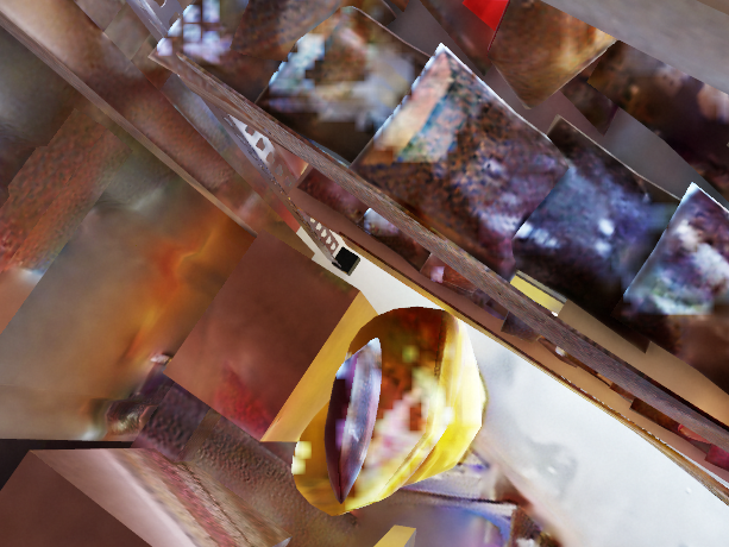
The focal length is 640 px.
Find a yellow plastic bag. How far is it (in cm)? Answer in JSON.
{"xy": [431, 373], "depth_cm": 78.9}
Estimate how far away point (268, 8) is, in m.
0.466
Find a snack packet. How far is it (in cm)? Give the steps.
Location: (497, 170)
Opposite edges: (396, 107), (535, 210)
Apparent span = √((535 − 396)² + (210 − 107)²) = 173 px
Physical span ≈ 12.0 cm
Depth = focal length × physical span / apparent span = 640 × 12.0 / 173 = 44.4 cm
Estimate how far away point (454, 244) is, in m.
0.430
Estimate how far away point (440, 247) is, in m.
0.455
